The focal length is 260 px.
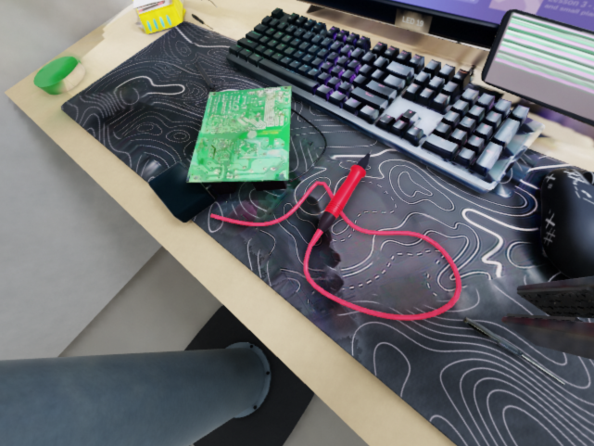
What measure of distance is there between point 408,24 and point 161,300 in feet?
3.914

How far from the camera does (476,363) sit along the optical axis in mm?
224

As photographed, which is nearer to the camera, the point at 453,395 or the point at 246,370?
the point at 453,395

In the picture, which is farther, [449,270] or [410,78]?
[410,78]

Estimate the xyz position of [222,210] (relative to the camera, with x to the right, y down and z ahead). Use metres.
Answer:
(-0.092, -0.018, 0.334)

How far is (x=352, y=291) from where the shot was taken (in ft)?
0.873

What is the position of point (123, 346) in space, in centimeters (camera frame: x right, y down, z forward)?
(-66.8, 47.2, 106.5)

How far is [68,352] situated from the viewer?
1.097 meters

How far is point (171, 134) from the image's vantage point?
407 millimetres

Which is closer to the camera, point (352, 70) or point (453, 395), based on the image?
point (453, 395)

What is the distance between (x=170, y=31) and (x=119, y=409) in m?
0.656

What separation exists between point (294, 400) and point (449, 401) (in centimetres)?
76.5

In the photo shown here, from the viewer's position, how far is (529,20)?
258mm

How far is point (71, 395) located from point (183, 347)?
79.2 cm

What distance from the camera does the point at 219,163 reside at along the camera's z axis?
0.980 feet

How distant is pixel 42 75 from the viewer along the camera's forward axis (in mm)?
520

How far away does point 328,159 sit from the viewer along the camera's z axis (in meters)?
0.336
